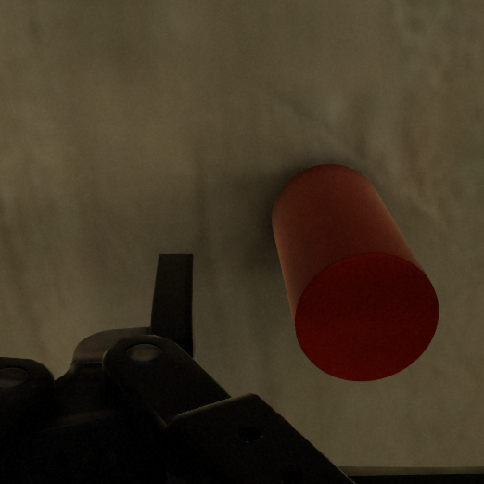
Along the approach axis only, how far from the fingertips to pixel (438, 157)?
A. 2.1 inches B. 1.2 inches
Answer: A
Homework: given the wrist camera view, must the robot's hand move up or down to point directly at pixel (438, 157)?
A. down B. up
Answer: B
Tell me which way, left or right, the TCP should go for pixel (438, 157).
A. right B. left
Answer: A
